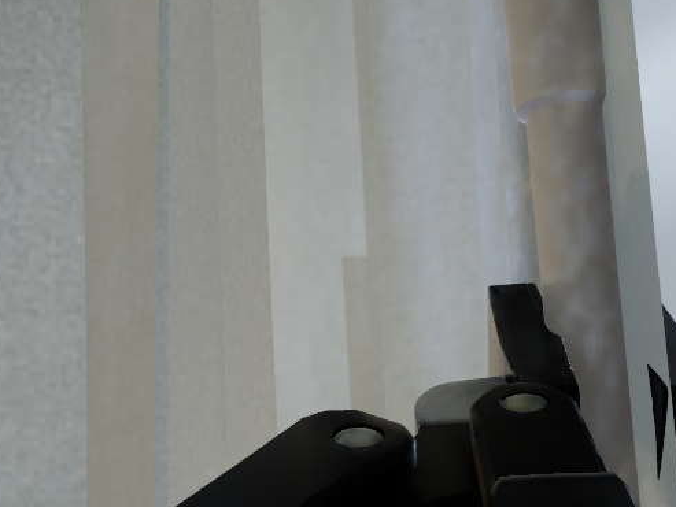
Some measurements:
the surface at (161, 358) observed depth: 22.0 cm.
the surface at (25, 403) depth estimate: 21.2 cm.
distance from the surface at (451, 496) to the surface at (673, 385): 3.2 cm.
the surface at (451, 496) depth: 11.6 cm.
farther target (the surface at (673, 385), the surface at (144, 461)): The surface at (144, 461).
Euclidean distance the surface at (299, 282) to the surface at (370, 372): 1.9 cm.
